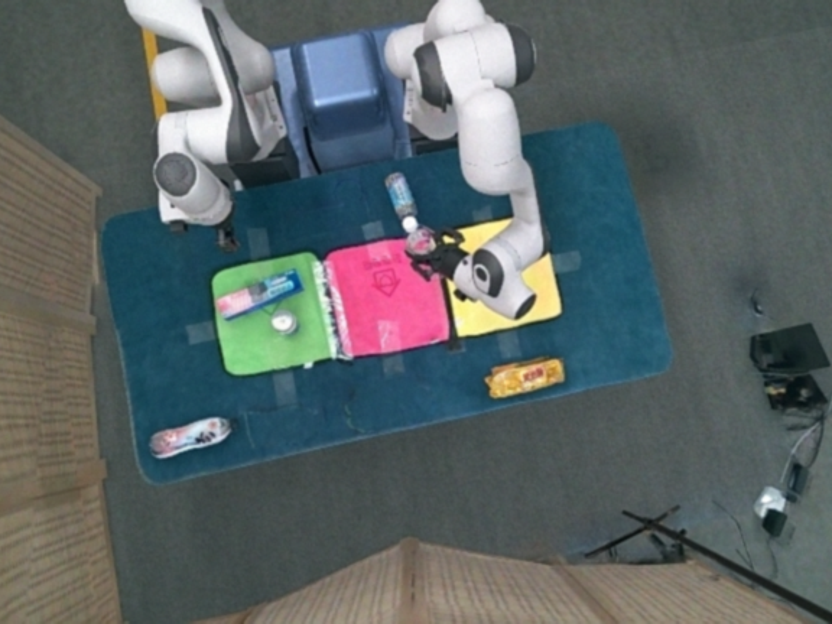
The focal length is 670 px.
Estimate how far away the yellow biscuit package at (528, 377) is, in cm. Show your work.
Physical span ≈ 18.4 cm
Edges: (489, 386), (563, 370)
Apparent span = √((563 − 489)² + (386 − 370)²) = 76 px
Distance from the camera = focal length × physical span / apparent span = 670 × 18.4 / 76 = 162.2 cm
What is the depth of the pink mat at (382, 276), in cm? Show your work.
Physical span ≈ 35.0 cm
Edges: (366, 224), (406, 350)
Apparent span = √((406 − 366)² + (350 − 224)²) = 132 px
Distance from the camera = focal length × physical span / apparent span = 670 × 35.0 / 132 = 177.7 cm
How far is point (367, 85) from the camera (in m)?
1.786
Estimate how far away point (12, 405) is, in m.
1.857
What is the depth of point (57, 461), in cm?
203.4
